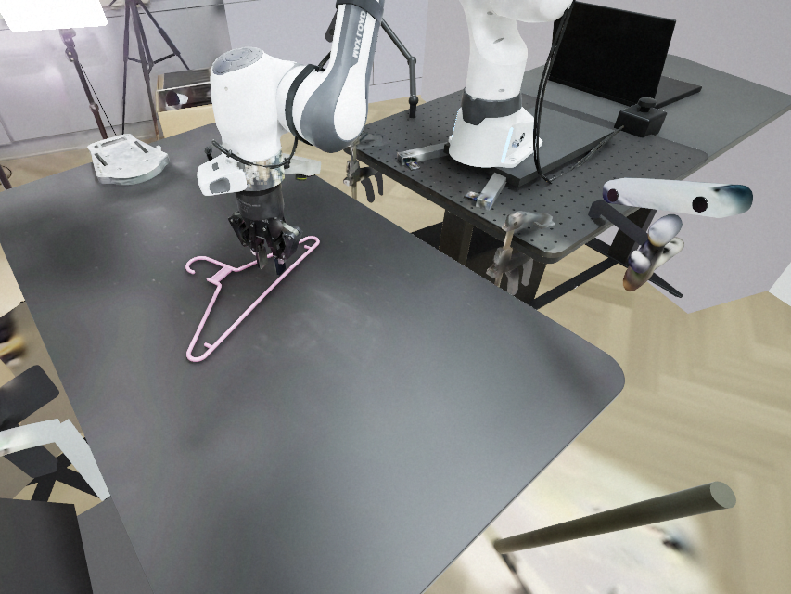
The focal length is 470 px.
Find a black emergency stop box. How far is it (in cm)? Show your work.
Pixel: (631, 118)
Edges: (623, 109), (662, 124)
Span in pixels = sqrt((662 - 623)^2 + (124 - 109)^2) = 42 px
Actual span ≈ 10.1 cm
Depth = focal length * actual span / span in pixels = 470 * 10.1 / 42 = 113.0 cm
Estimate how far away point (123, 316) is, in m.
0.864
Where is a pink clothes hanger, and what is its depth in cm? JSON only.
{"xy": [227, 269], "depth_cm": 94.0}
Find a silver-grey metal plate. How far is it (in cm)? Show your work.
Pixel: (143, 169)
Edges: (95, 169), (160, 148)
Span in pixels = sqrt((160 - 95)^2 + (169 - 148)^2) = 68 px
Actual span ≈ 17.5 cm
Depth = focal length * actual span / span in pixels = 470 * 17.5 / 68 = 121.0 cm
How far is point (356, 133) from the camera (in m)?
0.661
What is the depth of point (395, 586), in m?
0.527
